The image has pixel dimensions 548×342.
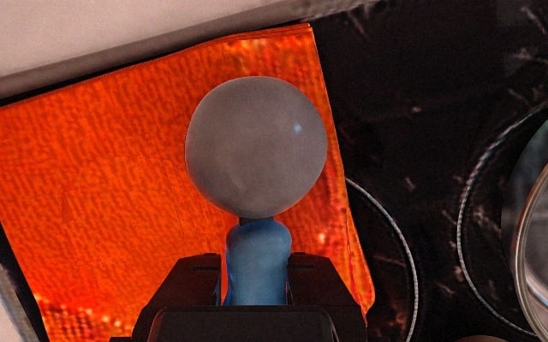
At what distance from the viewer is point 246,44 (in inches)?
6.88

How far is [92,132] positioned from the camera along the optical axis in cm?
18.6

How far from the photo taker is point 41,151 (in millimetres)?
188

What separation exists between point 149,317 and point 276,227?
41mm

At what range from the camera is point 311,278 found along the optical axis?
0.155m

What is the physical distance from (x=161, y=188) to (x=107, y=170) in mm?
17

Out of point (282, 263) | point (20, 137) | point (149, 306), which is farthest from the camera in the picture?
point (20, 137)

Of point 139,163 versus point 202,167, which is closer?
point 202,167

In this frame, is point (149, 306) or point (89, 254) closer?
point (149, 306)

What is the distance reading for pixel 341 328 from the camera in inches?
5.20

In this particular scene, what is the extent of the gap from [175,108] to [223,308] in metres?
0.092

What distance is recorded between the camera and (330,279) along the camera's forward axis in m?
0.155

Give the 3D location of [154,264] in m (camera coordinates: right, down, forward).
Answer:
(-0.038, 0.030, 0.204)

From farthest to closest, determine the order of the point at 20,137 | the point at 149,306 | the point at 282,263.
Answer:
the point at 20,137 > the point at 282,263 > the point at 149,306

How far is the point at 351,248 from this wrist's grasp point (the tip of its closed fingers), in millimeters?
40

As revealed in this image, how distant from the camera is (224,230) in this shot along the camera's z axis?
0.198 meters

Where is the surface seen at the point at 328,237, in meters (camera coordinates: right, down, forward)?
(0.017, 0.020, 0.197)

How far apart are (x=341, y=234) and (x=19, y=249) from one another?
0.100 m

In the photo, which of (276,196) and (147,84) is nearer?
(276,196)

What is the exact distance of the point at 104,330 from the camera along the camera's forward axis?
0.210 m

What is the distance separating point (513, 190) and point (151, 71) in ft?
0.359

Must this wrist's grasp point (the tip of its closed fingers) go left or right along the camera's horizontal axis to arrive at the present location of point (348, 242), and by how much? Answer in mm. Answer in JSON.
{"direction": "right", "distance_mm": 28}

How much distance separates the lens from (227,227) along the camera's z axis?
19.8 cm

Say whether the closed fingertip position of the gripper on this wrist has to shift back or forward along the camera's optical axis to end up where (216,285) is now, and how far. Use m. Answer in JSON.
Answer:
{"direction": "back", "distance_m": 0.022}

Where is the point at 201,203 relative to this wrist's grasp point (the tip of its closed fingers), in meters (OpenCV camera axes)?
(-0.017, -0.020, 0.020)

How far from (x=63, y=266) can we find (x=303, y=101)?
10.0 centimetres

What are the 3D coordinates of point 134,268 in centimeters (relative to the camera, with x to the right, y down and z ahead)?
(-4.5, 3.1, 20.4)
